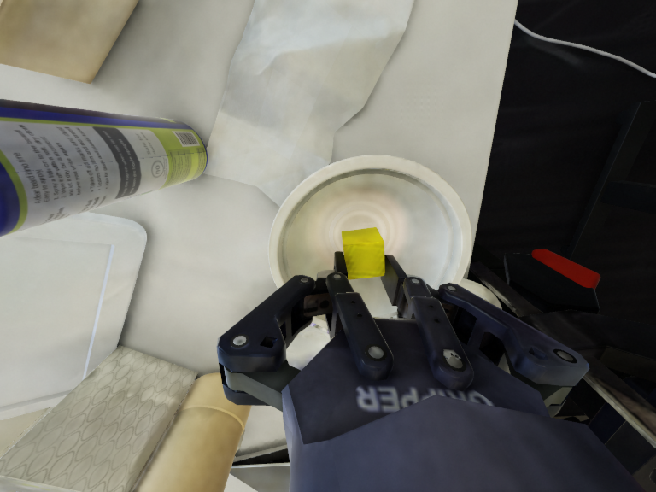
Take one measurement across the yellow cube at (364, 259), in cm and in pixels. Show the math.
Physical size ≈ 3.9 cm
Endpoints: (361, 228), (367, 277)
Size in pixels = √((367 - 361)² + (277 - 228)²) = 49 px
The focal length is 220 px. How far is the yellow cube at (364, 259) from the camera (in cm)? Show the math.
Distance = focal length × physical size / size in pixels = 220 × 3.9 / 49 = 17.5 cm
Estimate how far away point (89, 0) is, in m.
0.131
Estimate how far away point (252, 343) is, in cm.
7.7
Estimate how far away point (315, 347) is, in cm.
29.4
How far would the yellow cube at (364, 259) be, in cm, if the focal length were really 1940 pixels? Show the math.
Distance = focal length × physical size / size in pixels = 1940 × 3.9 / 49 = 154.4 cm
